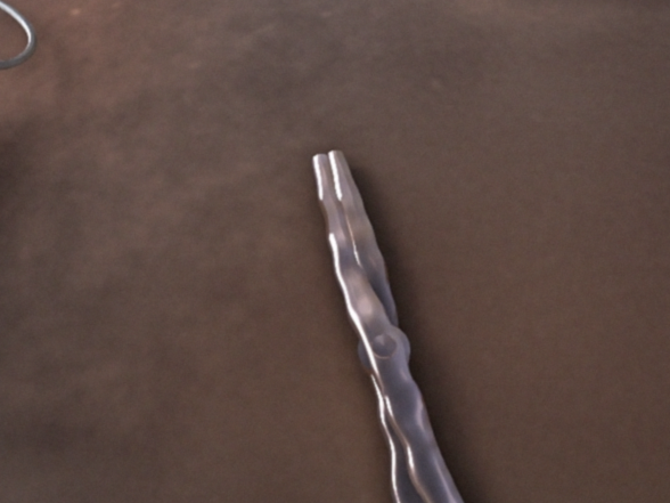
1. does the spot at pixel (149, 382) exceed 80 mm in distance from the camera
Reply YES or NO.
YES.
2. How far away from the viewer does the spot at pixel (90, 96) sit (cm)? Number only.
26.7
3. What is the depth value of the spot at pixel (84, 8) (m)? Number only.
0.302
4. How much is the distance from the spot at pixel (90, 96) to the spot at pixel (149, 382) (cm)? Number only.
15.8
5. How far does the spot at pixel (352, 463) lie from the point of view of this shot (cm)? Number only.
17.2
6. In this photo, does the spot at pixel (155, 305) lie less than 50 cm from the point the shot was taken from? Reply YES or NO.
YES.
